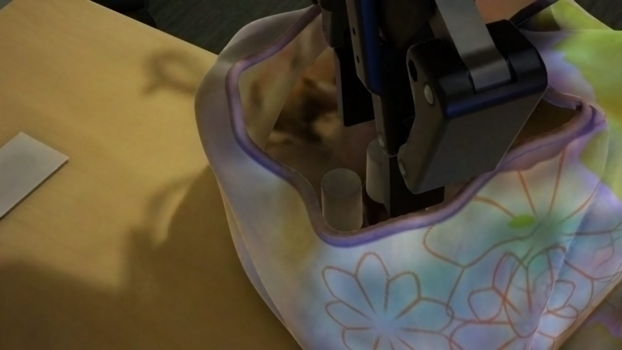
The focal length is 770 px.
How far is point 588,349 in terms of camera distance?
0.288 m

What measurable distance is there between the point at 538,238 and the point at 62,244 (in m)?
0.227

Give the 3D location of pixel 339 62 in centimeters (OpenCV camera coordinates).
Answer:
(1.0, -4.1, 28.0)

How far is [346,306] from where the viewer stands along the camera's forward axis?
0.259 m

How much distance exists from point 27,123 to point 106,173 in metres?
0.063

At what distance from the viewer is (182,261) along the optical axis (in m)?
0.361

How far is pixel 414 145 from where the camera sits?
207 millimetres

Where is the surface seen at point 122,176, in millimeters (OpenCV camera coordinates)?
(-97, 1, 396)

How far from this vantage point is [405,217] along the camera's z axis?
0.794ft

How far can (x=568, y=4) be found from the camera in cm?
30.9

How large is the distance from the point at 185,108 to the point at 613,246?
0.245 metres

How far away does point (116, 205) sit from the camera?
0.384m

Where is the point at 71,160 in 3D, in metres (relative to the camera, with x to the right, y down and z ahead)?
(-0.126, -0.008, 0.405)

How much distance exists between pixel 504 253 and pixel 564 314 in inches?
1.42

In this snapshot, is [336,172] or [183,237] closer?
[336,172]

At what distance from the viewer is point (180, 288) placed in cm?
35.1

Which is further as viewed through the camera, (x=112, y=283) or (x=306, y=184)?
(x=112, y=283)

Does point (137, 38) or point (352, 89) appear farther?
point (137, 38)

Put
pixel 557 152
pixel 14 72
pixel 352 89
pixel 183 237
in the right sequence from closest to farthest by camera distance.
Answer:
pixel 557 152, pixel 352 89, pixel 183 237, pixel 14 72

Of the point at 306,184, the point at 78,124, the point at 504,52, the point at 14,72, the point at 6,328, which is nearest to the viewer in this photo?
the point at 504,52

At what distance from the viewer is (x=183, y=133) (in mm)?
413

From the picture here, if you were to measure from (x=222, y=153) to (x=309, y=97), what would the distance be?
81 millimetres

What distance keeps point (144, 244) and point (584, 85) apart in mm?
213
